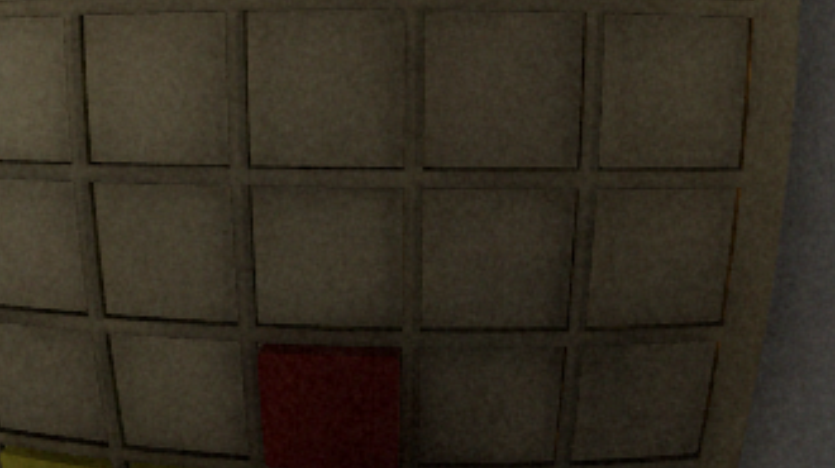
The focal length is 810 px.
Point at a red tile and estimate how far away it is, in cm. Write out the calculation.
Location: (304, 400)
Edge pixels: (261, 408), (399, 408)
Size in pixels = 399 − 261 = 138 px
Actual size ≈ 2.5 cm
Depth = focal length × actual size / size in pixels = 810 × 2.5 / 138 = 14.7 cm
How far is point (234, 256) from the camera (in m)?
0.140
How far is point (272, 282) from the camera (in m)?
0.141
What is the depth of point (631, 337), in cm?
13.8
